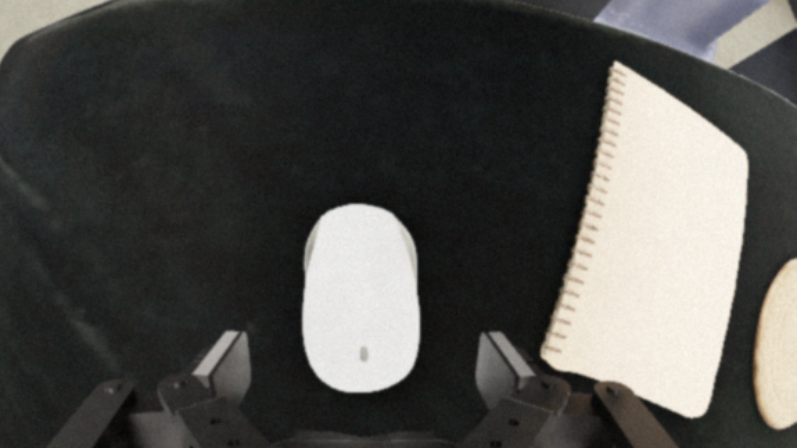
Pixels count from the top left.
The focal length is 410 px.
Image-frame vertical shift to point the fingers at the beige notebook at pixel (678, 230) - up
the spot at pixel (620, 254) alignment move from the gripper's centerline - right: 0.159 meters and up: 0.024 meters
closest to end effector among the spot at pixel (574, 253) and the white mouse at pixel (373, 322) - the white mouse at pixel (373, 322)
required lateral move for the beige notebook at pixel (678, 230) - right
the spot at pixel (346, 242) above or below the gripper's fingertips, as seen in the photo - above
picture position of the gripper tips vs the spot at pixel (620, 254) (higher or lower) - lower
